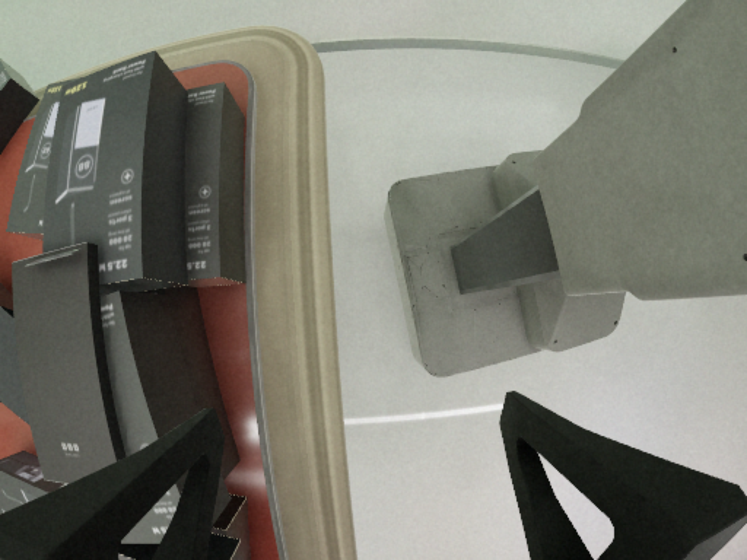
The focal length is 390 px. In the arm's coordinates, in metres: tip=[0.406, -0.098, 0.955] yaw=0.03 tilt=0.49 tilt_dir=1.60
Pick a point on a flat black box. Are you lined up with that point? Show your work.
Flat black box: pixel (41, 306)
Going straight down, the gripper lands at: (362, 321)
Gap right in the picture ≈ -0.224 m
Gap up in the picture ≈ 0.037 m
Picture right, in the arm's axes = (cos(yaw), sin(yaw)) = (cos(0.03), sin(0.03)) = (1.000, 0.030)
Picture up, in the arm's axes = (-sin(yaw), cos(yaw)) = (-0.030, 1.000)
Move = gap right × picture right + gap up × picture up = -0.224 × (1.000, 0.030) + 0.037 × (-0.030, 1.000) = (-0.225, 0.030) m
Goal = tip + move = (0.406, -0.098) + (-0.225, 0.030) = (0.181, -0.068) m
Distance to move = √((-0.225)² + 0.030²) = 0.227 m
Lined up (within 0.02 m)? 0.227 ≥ 0.02, so no
